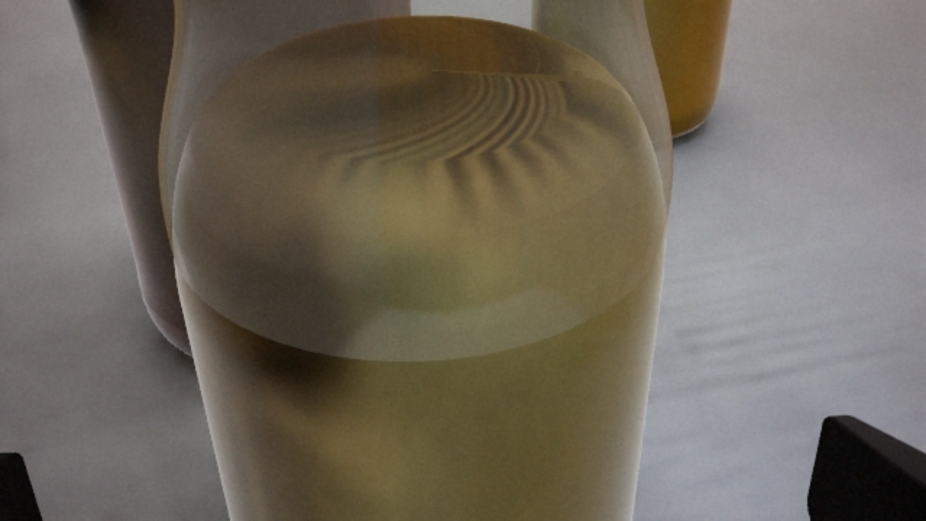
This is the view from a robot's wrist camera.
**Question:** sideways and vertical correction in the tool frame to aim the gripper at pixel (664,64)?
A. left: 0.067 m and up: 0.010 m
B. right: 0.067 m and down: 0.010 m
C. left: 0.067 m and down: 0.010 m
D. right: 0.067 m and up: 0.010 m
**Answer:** B.

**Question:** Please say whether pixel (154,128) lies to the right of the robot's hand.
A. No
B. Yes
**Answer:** A.

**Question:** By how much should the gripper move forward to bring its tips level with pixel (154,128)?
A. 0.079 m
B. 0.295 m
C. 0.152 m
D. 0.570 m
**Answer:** A.

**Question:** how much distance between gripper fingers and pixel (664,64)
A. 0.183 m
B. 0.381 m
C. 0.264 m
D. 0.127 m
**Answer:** A.

